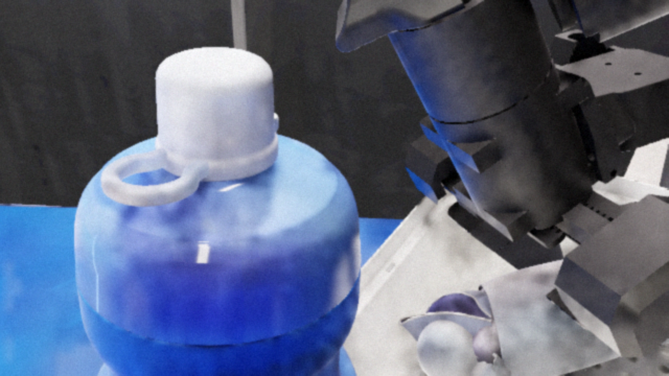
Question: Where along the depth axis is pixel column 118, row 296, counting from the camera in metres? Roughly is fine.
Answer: 0.15

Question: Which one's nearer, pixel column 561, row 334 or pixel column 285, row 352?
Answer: pixel column 285, row 352

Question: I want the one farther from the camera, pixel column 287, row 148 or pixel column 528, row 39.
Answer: pixel column 528, row 39

